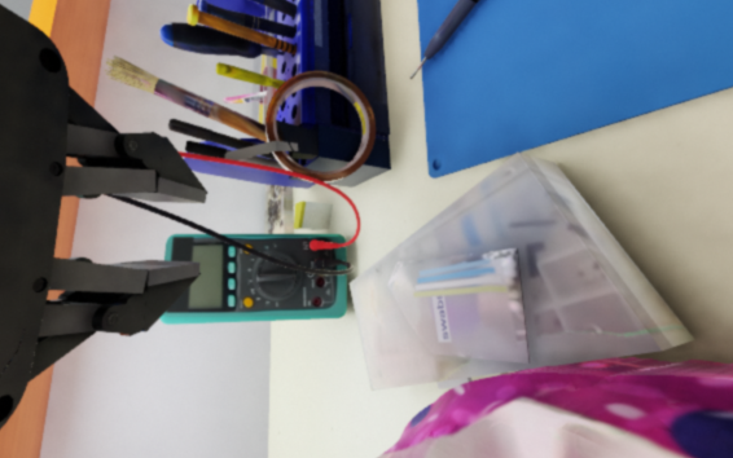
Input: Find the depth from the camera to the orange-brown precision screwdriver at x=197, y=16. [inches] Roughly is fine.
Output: Somewhere near 8 in.
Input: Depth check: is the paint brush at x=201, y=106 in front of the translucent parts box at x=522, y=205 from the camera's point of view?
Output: No.
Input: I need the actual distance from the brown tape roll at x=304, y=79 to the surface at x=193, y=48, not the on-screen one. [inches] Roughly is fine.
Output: Around 4 in.
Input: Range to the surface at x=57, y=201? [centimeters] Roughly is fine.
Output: It's roughly 6 cm from the lens.
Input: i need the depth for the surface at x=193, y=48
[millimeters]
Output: 247 mm.
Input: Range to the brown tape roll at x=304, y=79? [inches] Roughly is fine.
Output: Roughly 10 in from the viewpoint.
